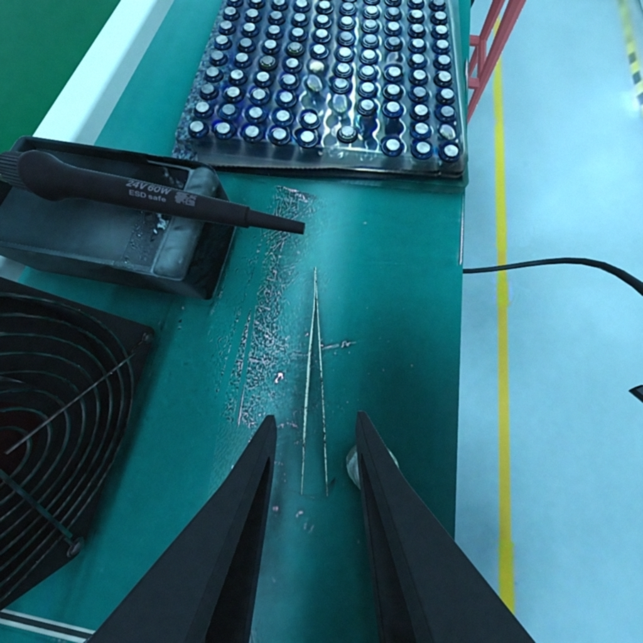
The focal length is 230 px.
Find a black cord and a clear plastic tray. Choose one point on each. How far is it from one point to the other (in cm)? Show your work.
Black cord: pixel (635, 285), depth ≈ 15.1 cm
Clear plastic tray: pixel (367, 169), depth ≈ 17.5 cm
Offset in the image plane ≈ 19.1 cm
Depth offset = 17.5 - 15.1 = 2.4 cm
Total distance = √(offset in the image plane² + depth offset²) = √(19.1² + 2.4²) = 19.3 cm
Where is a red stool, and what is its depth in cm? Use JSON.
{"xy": [495, 51], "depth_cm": 91.1}
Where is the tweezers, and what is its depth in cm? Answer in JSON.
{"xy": [322, 390], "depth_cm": 13.4}
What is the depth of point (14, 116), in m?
0.197
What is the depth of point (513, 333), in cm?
90.9
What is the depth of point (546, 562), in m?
0.724
